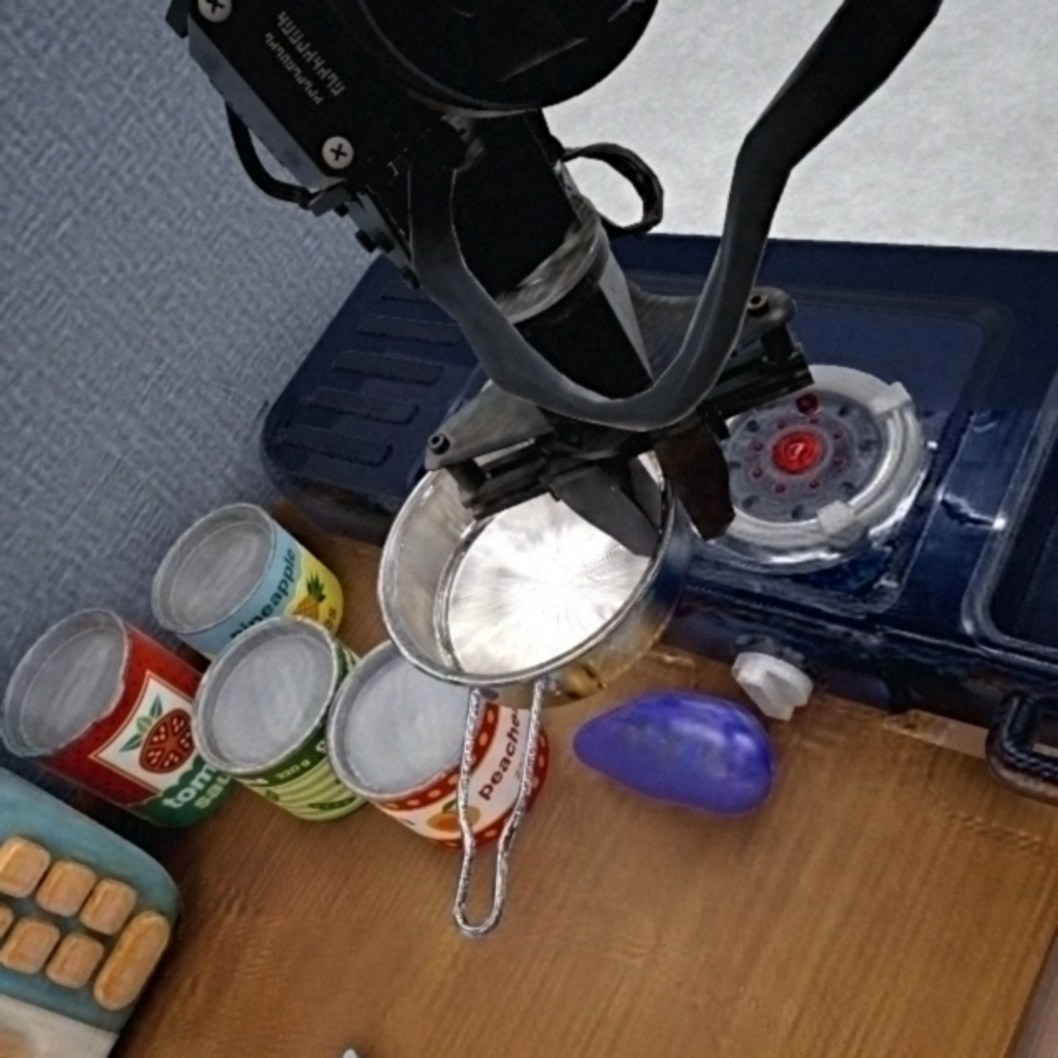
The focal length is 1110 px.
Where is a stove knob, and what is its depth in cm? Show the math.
Position in the image: (774, 696)
Endpoints: (752, 698), (789, 664)
Apparent size = √((789 − 752)² + (698 − 664)²) = 50 px
Actual size ≈ 1.8 cm
Depth = focal length × actual size ÷ apparent size = 1110 × 1.8 ÷ 50 = 40.0 cm
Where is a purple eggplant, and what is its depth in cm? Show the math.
Position in the image: (708, 736)
Endpoints: (583, 723), (776, 771)
Apparent size = √((776 − 583)² + (771 − 723)²) = 199 px
Actual size ≈ 7.1 cm
Depth = focal length × actual size ÷ apparent size = 1110 × 7.1 ÷ 199 = 39.6 cm
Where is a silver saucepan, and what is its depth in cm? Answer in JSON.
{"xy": [551, 619], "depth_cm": 34.6}
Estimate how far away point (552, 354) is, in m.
0.263
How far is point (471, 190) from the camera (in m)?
0.227
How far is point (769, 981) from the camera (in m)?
0.351
